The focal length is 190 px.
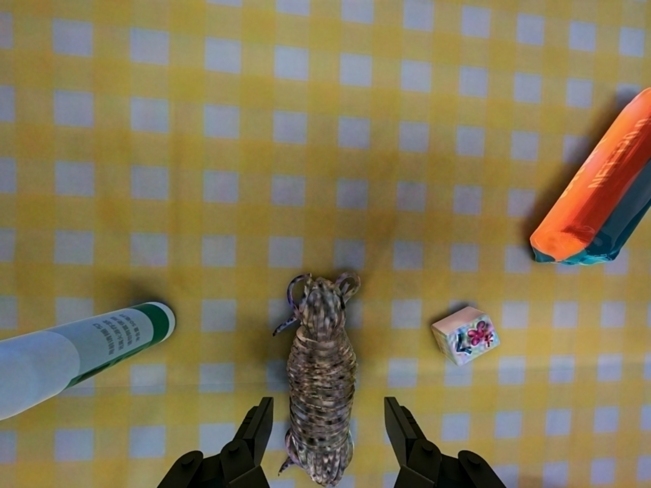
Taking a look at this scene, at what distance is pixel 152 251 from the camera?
15.8cm

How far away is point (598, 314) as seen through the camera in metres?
0.194

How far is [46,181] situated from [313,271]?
219 mm

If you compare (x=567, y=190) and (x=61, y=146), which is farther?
(x=567, y=190)

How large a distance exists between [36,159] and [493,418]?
1.485 ft

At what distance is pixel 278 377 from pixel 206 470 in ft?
0.268

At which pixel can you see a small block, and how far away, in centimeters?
[462, 325], 16.1 centimeters

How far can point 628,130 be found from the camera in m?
0.162

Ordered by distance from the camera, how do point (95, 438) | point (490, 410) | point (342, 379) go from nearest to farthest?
point (342, 379)
point (95, 438)
point (490, 410)

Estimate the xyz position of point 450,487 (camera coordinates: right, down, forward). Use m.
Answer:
(0.055, 0.108, 0.086)

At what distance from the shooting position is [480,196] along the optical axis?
18.1 cm

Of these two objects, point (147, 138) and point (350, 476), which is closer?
point (147, 138)

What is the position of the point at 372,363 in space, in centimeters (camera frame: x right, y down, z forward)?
(4.2, 10.9, 17.6)

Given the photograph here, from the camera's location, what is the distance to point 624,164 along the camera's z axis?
5.96 inches

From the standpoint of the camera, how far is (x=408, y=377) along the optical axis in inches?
7.06

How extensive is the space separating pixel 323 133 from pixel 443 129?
0.360 ft

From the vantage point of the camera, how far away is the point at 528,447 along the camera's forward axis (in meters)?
0.191

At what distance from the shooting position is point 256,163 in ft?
0.536
